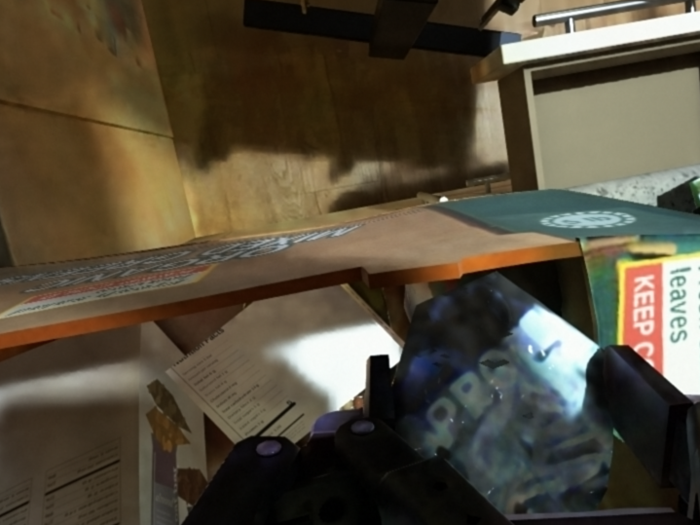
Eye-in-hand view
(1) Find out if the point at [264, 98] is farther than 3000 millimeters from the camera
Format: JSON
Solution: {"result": false}
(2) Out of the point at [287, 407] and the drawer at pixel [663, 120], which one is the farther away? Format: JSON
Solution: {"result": "drawer at pixel [663, 120]"}
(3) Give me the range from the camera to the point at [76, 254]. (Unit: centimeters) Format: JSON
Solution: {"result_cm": 70.9}
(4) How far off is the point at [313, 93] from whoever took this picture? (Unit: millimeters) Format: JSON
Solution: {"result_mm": 1335}
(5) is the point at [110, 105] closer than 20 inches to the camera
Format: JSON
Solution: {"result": false}
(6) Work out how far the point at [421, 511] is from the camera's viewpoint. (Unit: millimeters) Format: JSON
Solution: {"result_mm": 84}
